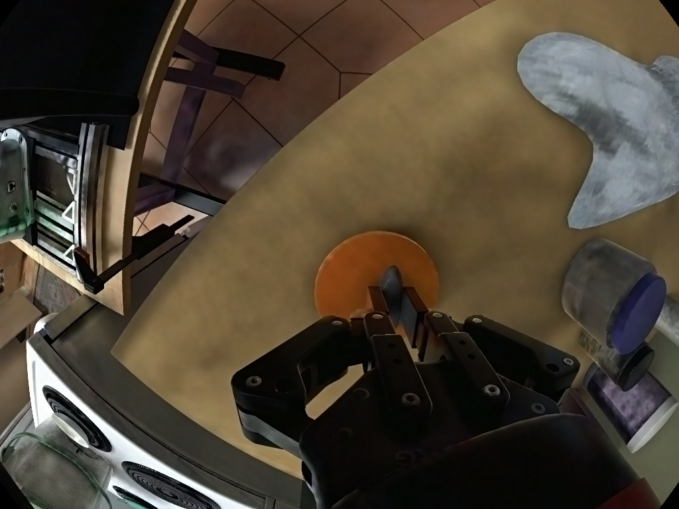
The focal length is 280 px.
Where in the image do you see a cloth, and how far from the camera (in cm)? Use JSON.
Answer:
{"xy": [566, 86], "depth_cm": 12.8}

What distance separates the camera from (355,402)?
0.073 metres

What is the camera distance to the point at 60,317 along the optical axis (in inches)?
12.69

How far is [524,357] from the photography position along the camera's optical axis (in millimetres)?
92

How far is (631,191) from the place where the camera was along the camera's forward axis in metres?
0.150

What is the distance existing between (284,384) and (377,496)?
51 millimetres

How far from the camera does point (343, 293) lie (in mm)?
169

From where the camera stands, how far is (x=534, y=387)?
0.257 feet

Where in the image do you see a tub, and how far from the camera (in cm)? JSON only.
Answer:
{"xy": [625, 305], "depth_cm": 12.8}

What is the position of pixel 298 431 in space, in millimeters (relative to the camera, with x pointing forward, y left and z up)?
(69, 12, -50)

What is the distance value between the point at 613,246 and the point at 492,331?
0.599 ft

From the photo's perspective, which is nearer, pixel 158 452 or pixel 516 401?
pixel 516 401

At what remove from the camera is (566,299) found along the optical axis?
0.638 feet

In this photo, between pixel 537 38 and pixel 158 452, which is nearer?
pixel 537 38

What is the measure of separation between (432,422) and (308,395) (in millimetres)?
52

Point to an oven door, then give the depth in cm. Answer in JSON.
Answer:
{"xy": [69, 313], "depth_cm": 34.7}

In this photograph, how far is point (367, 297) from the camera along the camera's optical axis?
16.6 cm

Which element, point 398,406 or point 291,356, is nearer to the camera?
point 398,406

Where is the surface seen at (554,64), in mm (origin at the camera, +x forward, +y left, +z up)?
(127, -154, 136)

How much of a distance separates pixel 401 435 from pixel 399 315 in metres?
0.109
